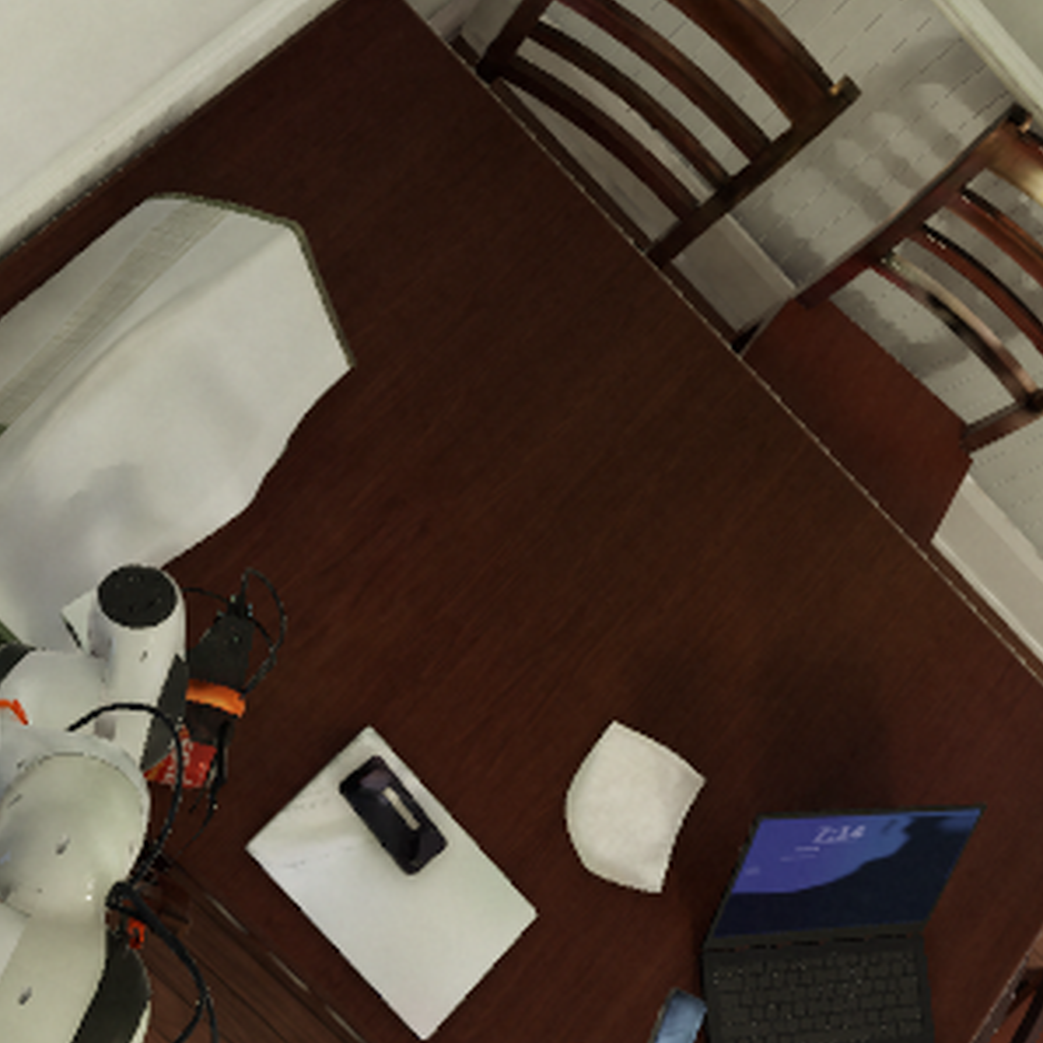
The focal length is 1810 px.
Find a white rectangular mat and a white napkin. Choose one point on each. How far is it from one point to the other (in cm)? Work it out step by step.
White rectangular mat: pixel (425, 946), depth: about 205.8 cm
White napkin: pixel (631, 782), depth: about 222.0 cm
Offset across the image: about 28.9 cm
Depth offset = 222.0 - 205.8 = 16.2 cm
Distance = sqrt(offset across the image^2 + depth offset^2) = sqrt(28.9^2 + 16.2^2) = 33.1 cm
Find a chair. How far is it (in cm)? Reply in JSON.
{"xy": [894, 442], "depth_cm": 290.5}
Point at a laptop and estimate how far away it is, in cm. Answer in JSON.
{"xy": [761, 1037], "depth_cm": 220.6}
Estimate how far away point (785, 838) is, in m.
2.120
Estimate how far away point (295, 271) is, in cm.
200.0
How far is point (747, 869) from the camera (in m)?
2.132
